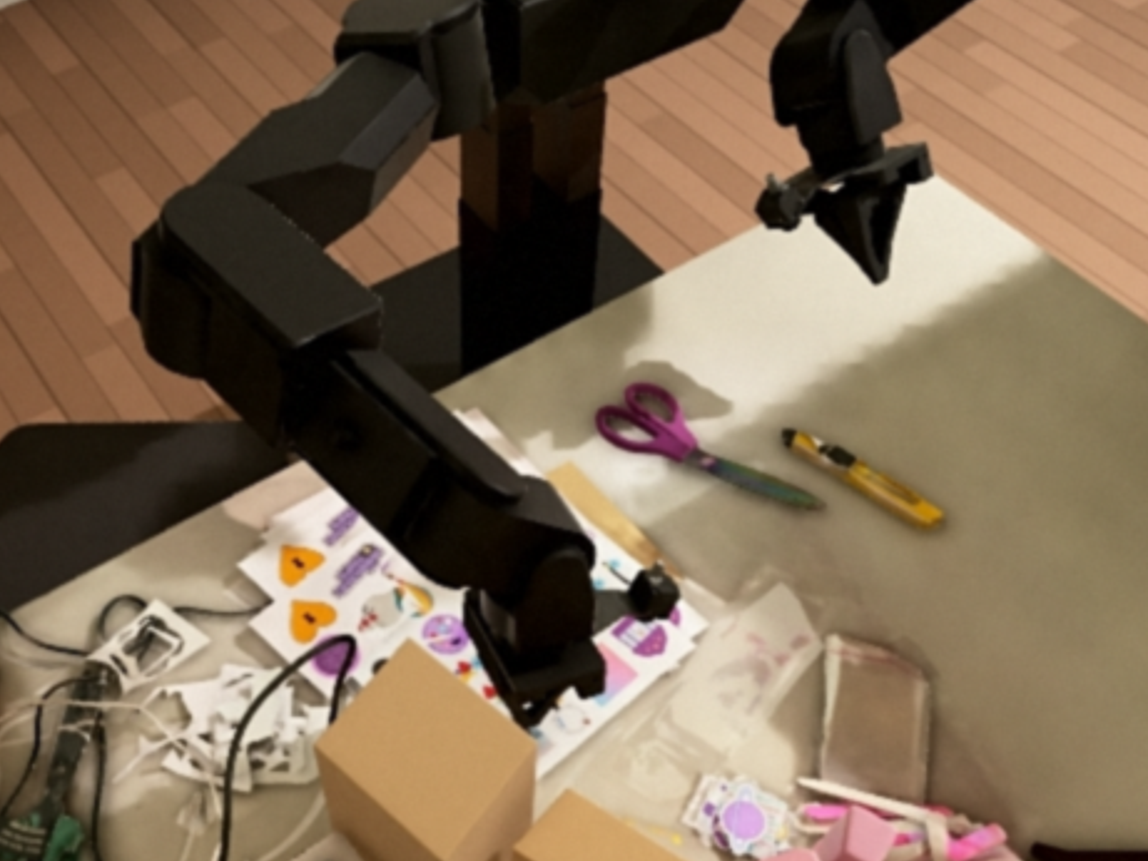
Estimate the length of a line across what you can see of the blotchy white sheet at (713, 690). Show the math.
Real span ≈ 7.2 cm
Edge pixels: (684, 667), (761, 728)
Span in the image = sqrt((761 - 684)^2 + (728 - 667)^2) = 98 px
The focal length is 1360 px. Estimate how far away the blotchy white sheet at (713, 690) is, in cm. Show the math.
Distance from the camera = focal length * real span / span in the image = 1360 * 7.2 / 98 = 99.9 cm
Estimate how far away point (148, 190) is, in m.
2.526
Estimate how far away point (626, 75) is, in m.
2.641
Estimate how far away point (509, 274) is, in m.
1.573
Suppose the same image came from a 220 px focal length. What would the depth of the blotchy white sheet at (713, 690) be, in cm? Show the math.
Distance from the camera = focal length * real span / span in the image = 220 * 7.2 / 98 = 16.2 cm
